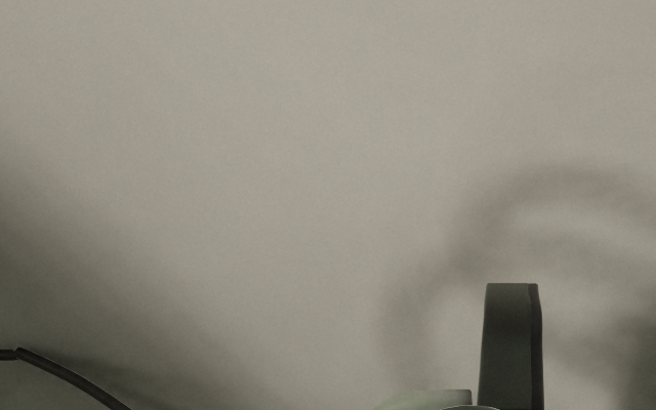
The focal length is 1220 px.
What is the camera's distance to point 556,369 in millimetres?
293

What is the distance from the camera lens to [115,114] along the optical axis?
264 millimetres

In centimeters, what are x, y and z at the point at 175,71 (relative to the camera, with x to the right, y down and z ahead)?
(-3.1, -2.8, 25.6)

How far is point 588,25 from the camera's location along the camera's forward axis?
0.24 metres

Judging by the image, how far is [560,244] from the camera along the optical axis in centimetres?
27.1

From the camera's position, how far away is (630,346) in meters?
0.29

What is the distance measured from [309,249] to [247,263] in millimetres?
15

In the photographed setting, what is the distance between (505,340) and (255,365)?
0.552 ft

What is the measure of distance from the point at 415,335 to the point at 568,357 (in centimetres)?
3.7

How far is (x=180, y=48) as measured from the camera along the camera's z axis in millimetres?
253

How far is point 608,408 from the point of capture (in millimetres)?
298

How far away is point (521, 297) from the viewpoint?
151 mm

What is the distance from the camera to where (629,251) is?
0.27m

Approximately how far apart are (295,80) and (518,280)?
70 mm

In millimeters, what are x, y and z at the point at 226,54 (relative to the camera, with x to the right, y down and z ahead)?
(-21, -31, 253)

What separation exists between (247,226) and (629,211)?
0.09 meters

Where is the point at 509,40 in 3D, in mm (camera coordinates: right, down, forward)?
(36, -33, 243)
